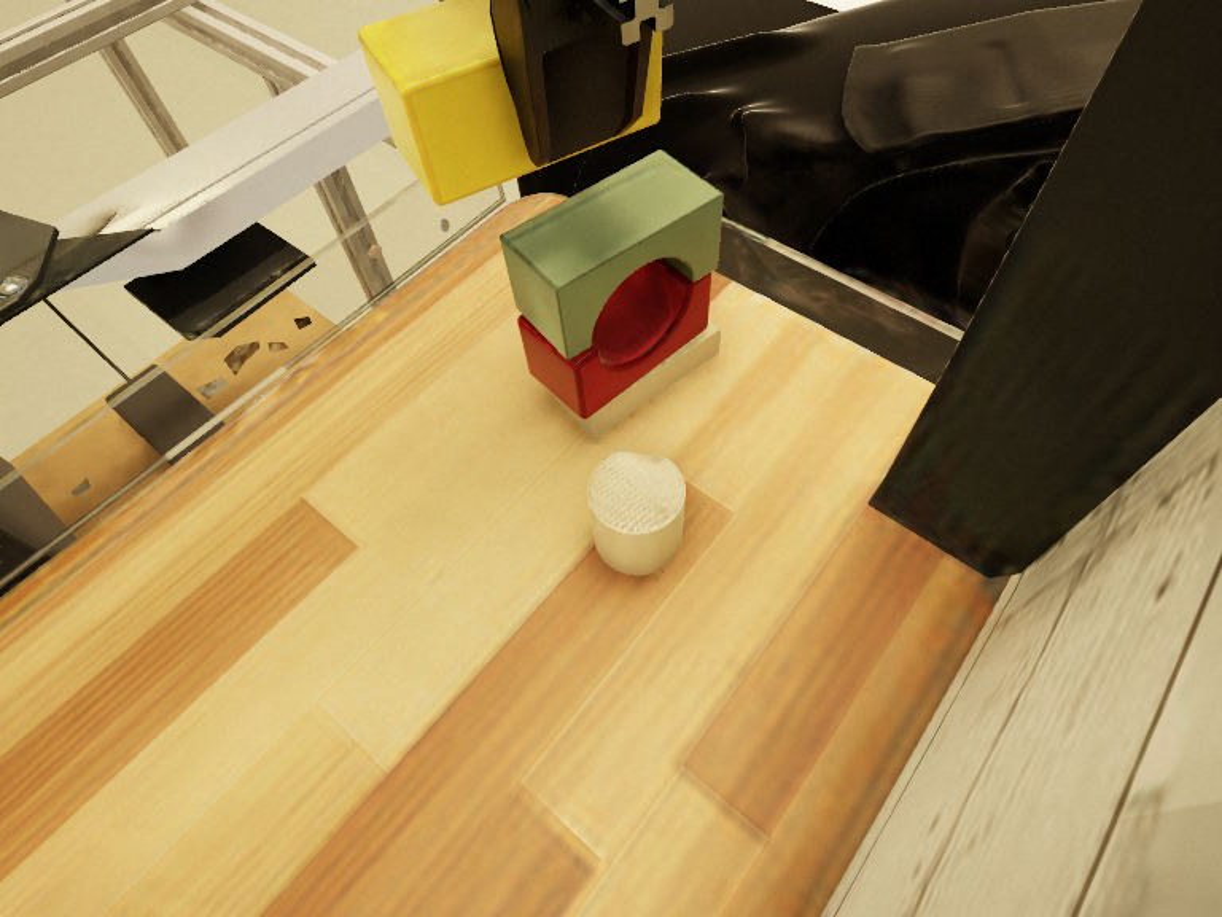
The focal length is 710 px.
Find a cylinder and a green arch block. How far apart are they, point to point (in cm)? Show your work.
Cylinder: at (637, 530), depth ≈ 19.7 cm
Green arch block: at (611, 234), depth ≈ 19.8 cm
Difference across the image ≈ 8.3 cm
Depth difference = 19.8 − 19.7 = 0.1 cm
Distance = √(difference across the image² + depth difference²) = √(8.3² + 0.1²) = 8.3 cm
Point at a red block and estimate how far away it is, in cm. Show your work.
Position in the image: (649, 295)
Opposite edges: (533, 375), (709, 302)
Size in the image = √((709 − 533)² + (375 − 302)²) = 191 px
Actual size ≈ 6.5 cm
Depth = focal length × actual size / size in the image = 710 × 6.5 / 191 = 24.2 cm
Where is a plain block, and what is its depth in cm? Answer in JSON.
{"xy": [707, 343], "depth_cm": 25.6}
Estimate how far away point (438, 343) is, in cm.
27.8
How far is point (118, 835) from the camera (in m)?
0.190
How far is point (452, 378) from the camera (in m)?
0.268
